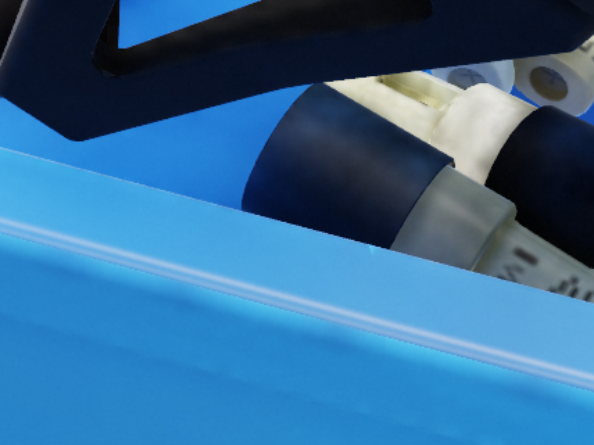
> Distance from camera: which is greater, pixel (324,197) or pixel (147,237)?
pixel (324,197)
> Distance from camera: which is greater, pixel (279,248) or pixel (278,9)?
pixel (278,9)
> Does pixel (519,252) sit beyond the 30 in mark from the camera? True or false?
false
> Distance of pixel (372,175) from the lens?
14.4 in
> depth from camera for pixel (90,112)
13.6 in
> Distance, pixel (147,237) to pixel (278,9)?
2.5 in
